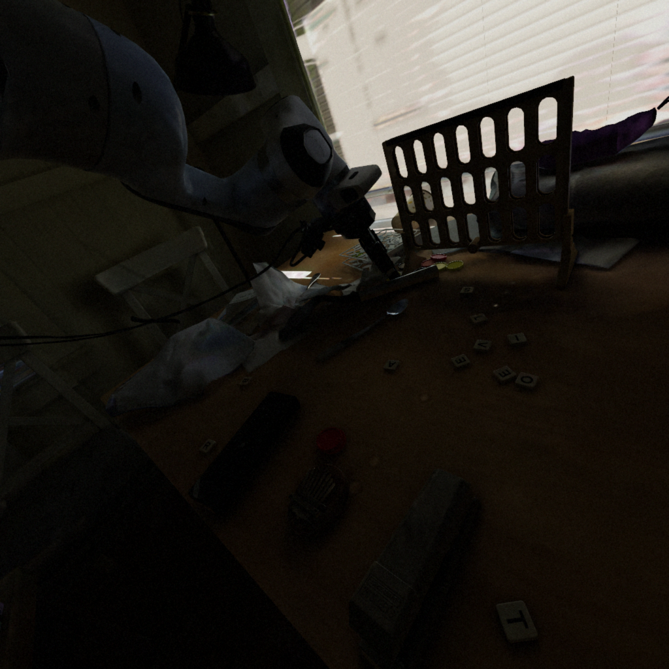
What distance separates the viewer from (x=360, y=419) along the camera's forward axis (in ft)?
1.275

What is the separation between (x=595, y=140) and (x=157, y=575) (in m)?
1.690

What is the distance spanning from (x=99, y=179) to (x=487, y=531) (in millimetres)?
1580

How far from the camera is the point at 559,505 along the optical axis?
0.812ft

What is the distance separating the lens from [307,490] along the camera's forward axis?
0.312m

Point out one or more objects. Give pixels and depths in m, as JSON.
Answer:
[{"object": "white bag", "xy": [215, 341], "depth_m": 0.631}, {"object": "black remote control", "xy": [218, 482], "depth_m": 0.354}, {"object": "game rack", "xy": [556, 196], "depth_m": 0.426}, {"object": "chair", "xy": [151, 257], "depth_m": 1.244}, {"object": "floor lamp", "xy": [204, 72], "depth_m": 0.749}, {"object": "long grey box", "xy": [416, 581], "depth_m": 0.197}]

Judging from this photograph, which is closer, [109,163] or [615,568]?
[615,568]

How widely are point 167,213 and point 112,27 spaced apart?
658 mm

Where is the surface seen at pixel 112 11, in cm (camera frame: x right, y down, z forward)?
(-82.9, -120.7, 117.0)

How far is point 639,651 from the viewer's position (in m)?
0.180

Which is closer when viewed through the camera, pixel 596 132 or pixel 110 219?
pixel 596 132

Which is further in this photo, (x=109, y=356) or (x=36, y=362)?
(x=109, y=356)

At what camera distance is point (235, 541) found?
0.319m

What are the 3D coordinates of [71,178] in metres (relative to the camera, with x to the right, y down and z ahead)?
(-0.956, -0.566, 1.138)

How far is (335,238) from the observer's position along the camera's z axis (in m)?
1.045

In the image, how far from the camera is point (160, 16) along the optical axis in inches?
44.30

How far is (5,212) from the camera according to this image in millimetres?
1032

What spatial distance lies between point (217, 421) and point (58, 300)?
1117mm
